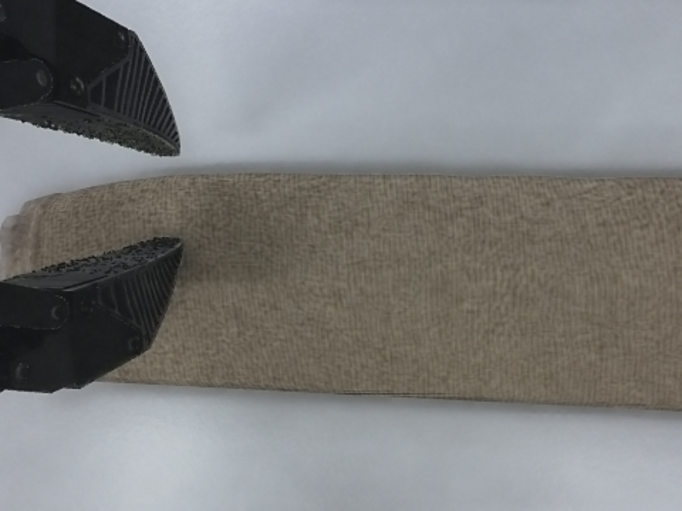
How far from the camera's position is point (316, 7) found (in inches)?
8.57

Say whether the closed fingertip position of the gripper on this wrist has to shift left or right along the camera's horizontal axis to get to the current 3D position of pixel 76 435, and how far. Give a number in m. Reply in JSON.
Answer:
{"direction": "left", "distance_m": 0.049}

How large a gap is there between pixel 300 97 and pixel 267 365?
111 mm

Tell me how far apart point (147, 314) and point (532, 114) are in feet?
0.525

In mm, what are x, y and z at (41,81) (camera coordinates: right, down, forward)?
(-64, -38, 114)

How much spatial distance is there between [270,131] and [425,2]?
0.270 feet

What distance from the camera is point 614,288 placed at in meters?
0.178

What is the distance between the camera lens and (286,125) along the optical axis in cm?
21.8

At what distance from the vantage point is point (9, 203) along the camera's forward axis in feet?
0.775

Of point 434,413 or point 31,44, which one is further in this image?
point 434,413

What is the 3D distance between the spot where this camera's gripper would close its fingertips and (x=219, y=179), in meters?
0.020

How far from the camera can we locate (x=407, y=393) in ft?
0.655

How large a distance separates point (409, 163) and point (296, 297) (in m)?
0.071

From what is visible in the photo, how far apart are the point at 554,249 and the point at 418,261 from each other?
0.158 feet

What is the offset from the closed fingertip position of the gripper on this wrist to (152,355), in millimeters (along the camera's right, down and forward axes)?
(-9, 62, 9)

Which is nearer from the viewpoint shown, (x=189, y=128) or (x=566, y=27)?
(x=566, y=27)

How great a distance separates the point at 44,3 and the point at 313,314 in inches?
4.88

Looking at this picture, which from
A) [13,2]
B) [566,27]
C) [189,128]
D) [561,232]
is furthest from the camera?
[189,128]

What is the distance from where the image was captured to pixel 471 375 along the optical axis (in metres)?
0.192

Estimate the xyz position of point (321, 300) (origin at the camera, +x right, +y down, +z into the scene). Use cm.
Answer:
(-0.7, 1.7, 19.4)

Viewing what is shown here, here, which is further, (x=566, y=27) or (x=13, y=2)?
(x=566, y=27)

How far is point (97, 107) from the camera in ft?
0.438

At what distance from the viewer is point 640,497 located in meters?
0.195

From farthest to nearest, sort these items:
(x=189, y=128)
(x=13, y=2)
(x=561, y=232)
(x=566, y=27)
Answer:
(x=189, y=128)
(x=566, y=27)
(x=561, y=232)
(x=13, y=2)

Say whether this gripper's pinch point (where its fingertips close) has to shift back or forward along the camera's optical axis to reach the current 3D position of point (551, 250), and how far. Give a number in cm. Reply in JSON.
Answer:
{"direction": "back", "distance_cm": 1.9}

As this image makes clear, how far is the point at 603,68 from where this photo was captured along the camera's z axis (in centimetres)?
20.0

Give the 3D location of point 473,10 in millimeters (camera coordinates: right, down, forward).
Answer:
(54, -99, 208)
